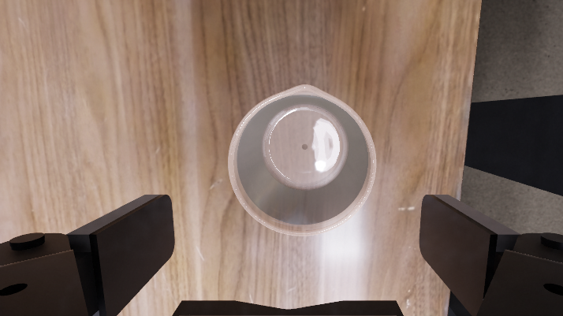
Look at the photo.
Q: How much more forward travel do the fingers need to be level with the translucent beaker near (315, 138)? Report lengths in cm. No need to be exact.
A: The translucent beaker near (315, 138): 13 centimeters.
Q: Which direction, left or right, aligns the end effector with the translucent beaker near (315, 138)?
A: Right, as far as I can tell.
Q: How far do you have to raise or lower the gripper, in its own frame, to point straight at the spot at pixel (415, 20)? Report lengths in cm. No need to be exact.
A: For the arm to point straight at the spot at pixel (415, 20), its up/down shift in the gripper's own frame is 10 centimeters up.
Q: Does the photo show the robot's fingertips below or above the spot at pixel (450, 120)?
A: The robot's fingertips appear below the spot at pixel (450, 120) in the photo.
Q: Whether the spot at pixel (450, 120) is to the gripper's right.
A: yes
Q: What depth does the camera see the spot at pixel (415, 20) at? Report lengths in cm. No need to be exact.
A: Its depth is about 22 centimeters.
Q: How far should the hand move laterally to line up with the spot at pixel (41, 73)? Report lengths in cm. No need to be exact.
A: From here, 20 centimeters to the left.
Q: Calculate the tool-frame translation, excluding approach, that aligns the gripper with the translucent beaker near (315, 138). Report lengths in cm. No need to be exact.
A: The alignment correction needed for the translucent beaker near (315, 138) in the tool frame is 1 centimeter to the right and 2 centimeters up.
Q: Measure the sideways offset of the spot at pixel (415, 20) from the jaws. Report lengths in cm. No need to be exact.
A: 9 centimeters to the right to line up with the spot at pixel (415, 20).
